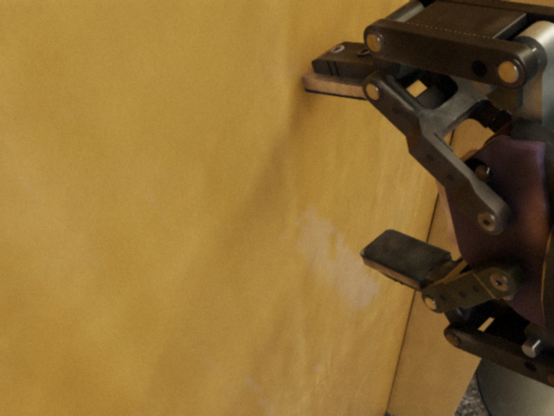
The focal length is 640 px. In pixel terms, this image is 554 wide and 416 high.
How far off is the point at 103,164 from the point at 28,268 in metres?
0.032

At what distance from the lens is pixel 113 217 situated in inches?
6.96

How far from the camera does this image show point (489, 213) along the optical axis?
0.647 feet

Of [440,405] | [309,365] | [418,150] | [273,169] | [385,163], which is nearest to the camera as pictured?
[418,150]

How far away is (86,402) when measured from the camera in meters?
0.204

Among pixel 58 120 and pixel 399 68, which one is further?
pixel 399 68

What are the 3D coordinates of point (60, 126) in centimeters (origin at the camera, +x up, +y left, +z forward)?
(1.8, 4.9, 14.4)

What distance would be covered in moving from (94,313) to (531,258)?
0.137 meters

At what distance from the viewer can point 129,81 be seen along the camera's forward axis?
0.523 ft

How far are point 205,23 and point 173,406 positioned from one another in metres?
0.165

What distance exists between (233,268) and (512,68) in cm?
14.3

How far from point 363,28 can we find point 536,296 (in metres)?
0.145

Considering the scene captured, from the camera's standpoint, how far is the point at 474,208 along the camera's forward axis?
201 millimetres

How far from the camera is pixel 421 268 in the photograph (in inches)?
10.85

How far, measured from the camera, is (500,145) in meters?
0.186

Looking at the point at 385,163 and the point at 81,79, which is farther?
the point at 385,163

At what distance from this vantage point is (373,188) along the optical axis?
431 mm

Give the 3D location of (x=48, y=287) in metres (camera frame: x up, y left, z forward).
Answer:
(-0.020, 0.059, 0.164)

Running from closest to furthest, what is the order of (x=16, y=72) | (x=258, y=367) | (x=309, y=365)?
(x=16, y=72), (x=258, y=367), (x=309, y=365)

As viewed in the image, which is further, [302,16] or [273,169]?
[273,169]

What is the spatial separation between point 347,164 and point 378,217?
0.449ft

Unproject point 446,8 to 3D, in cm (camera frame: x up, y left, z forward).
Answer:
(6.1, -5.2, 19.5)

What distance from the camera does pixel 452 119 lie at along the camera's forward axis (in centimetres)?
20.8
